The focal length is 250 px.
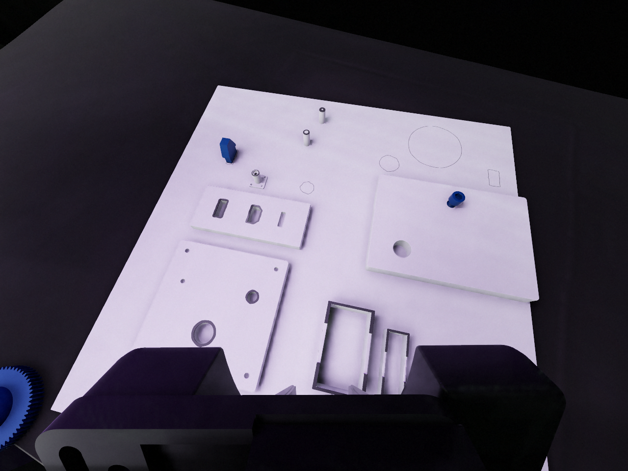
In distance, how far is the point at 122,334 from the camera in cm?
22.3

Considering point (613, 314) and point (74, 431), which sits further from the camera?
point (613, 314)

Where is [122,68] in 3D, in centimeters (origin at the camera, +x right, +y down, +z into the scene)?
(-28.3, -24.6, 36.9)

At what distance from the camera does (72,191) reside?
11.36 inches

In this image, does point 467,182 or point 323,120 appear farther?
point 323,120

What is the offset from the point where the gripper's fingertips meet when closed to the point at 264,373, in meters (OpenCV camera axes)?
(-0.047, 0.026, 0.067)

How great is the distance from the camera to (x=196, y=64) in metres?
0.371

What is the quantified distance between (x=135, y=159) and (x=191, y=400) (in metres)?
0.354

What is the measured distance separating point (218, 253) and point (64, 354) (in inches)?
6.26

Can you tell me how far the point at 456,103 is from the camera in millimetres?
334

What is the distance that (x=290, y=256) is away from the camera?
249 mm

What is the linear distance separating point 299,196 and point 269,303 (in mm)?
118

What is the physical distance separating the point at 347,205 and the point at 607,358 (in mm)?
264

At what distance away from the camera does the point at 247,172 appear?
28.8cm

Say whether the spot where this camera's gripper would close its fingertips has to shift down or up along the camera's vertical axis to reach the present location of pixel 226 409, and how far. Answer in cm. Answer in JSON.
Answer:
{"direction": "up", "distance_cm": 6.4}

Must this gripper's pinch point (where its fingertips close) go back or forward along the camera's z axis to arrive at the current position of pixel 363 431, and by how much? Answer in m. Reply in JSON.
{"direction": "back", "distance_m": 0.109}

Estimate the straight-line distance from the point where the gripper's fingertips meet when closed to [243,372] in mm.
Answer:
88

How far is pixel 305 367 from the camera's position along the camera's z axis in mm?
211

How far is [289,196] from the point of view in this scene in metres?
0.275

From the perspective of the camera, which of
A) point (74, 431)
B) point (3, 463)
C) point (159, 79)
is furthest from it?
point (159, 79)

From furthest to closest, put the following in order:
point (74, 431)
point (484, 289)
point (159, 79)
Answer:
point (159, 79), point (484, 289), point (74, 431)

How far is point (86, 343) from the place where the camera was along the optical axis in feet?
0.724

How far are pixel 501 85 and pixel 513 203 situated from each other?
8.17 inches

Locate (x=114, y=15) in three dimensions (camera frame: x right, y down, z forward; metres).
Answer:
(-0.336, -0.370, 0.421)

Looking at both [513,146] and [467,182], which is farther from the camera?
[513,146]

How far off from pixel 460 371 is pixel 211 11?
1.934 ft

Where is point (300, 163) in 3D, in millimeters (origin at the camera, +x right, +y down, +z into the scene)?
(-15, -85, 293)
